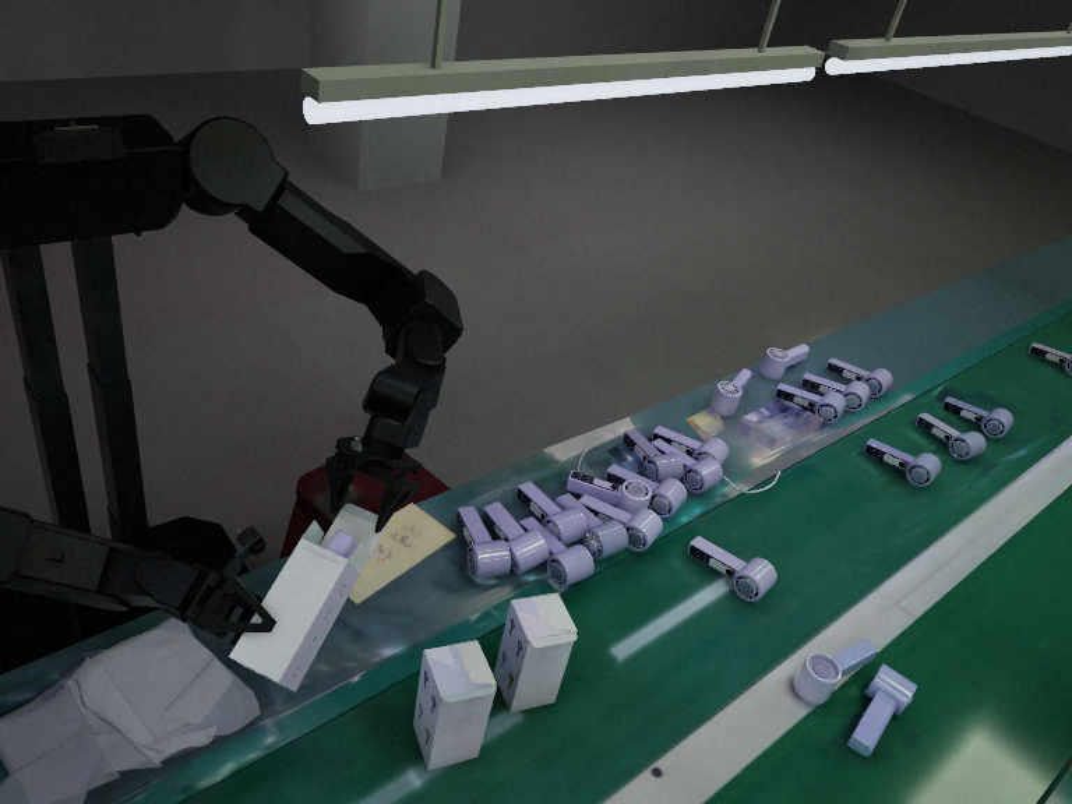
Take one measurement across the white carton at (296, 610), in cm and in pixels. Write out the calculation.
Physical size ≈ 25.7 cm
Edge pixels: (261, 675), (355, 505)
Size in the image = √((355 − 261)² + (675 − 505)²) = 194 px
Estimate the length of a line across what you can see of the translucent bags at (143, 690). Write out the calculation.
Physical size ≈ 15.8 cm
Edge pixels: (109, 725), (195, 639)
Size in the image = √((195 − 109)² + (725 − 639)²) = 122 px
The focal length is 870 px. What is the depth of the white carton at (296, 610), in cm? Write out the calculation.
Depth = focal length × physical size ÷ size in the image = 870 × 25.7 ÷ 194 = 115.3 cm
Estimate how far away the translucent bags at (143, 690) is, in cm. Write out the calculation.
Depth = focal length × physical size ÷ size in the image = 870 × 15.8 ÷ 122 = 112.7 cm
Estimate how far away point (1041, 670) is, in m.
1.489
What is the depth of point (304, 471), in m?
2.639
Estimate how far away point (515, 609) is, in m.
1.183
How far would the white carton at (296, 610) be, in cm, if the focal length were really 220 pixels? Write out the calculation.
Depth = focal length × physical size ÷ size in the image = 220 × 25.7 ÷ 194 = 29.1 cm
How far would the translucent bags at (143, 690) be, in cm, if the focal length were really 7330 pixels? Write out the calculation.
Depth = focal length × physical size ÷ size in the image = 7330 × 15.8 ÷ 122 = 949.3 cm
